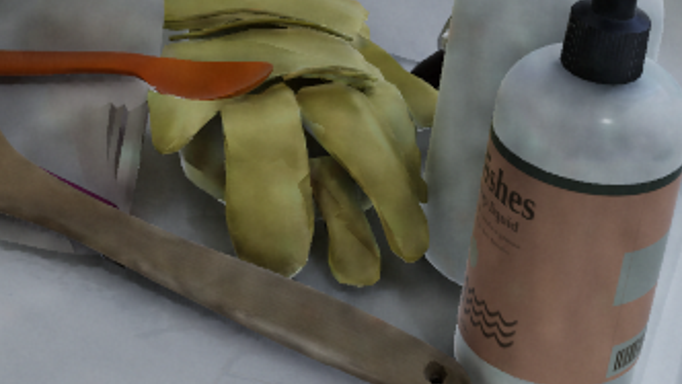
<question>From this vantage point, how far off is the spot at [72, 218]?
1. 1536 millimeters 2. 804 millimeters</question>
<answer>2</answer>
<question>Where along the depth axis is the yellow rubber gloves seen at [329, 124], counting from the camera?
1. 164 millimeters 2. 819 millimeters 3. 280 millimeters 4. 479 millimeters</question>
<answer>2</answer>
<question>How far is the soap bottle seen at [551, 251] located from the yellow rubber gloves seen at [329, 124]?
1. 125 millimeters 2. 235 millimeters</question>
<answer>1</answer>
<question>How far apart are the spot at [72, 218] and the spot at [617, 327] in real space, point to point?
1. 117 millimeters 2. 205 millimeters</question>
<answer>2</answer>
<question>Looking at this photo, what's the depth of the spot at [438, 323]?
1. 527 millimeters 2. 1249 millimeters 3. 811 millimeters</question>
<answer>3</answer>
